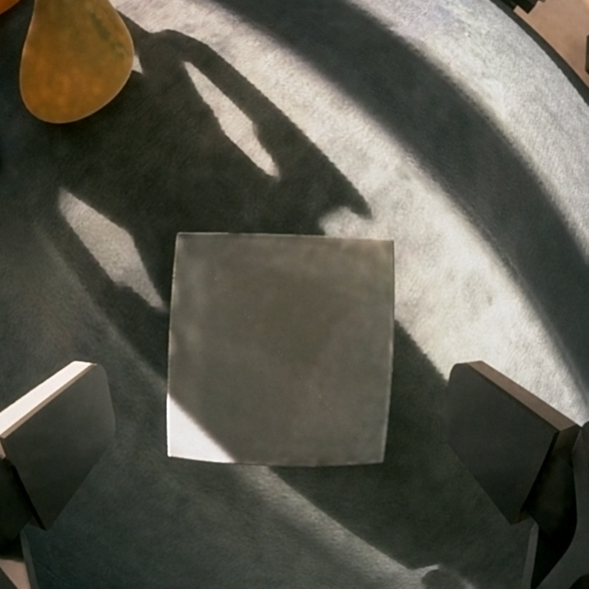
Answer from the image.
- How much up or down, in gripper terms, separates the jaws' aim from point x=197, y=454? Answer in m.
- Down: 0.024 metres
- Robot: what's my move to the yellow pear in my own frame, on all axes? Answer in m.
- Left: 0.097 metres, up: 0.131 metres, forward: 0.062 metres
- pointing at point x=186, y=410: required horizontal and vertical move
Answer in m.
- Left: 0.027 metres, down: 0.010 metres
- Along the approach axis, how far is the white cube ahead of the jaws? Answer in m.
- Roughly 0.011 metres
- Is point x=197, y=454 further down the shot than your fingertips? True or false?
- True
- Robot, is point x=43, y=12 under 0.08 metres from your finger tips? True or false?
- False
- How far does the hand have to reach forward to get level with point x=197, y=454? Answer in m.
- Roughly 0.006 metres
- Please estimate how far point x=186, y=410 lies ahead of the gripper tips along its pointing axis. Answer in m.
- Roughly 0.009 metres
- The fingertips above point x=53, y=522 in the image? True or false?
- True
